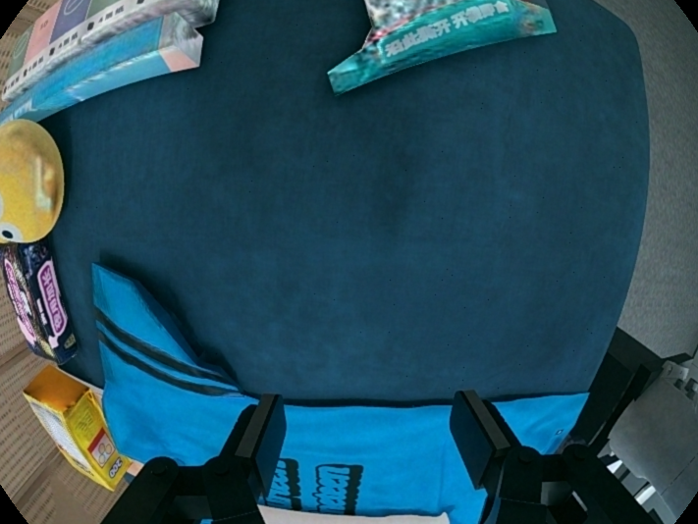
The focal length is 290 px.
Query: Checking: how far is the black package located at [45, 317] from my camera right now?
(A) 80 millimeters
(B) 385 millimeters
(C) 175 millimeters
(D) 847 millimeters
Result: (C)
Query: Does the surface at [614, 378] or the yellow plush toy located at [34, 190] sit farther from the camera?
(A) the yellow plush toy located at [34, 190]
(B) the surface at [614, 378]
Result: (B)
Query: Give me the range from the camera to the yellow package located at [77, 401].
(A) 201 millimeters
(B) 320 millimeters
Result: (A)
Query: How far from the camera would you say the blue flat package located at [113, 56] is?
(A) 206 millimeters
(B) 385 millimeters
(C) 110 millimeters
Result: (C)
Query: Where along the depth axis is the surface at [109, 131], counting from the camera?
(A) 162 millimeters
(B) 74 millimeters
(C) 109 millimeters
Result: (A)
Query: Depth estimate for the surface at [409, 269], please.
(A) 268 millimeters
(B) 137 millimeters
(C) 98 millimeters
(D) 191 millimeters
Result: (D)
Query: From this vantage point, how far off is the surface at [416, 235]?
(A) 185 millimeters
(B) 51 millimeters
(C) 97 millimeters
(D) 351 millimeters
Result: (A)
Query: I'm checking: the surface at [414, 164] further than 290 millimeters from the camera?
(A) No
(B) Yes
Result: (A)
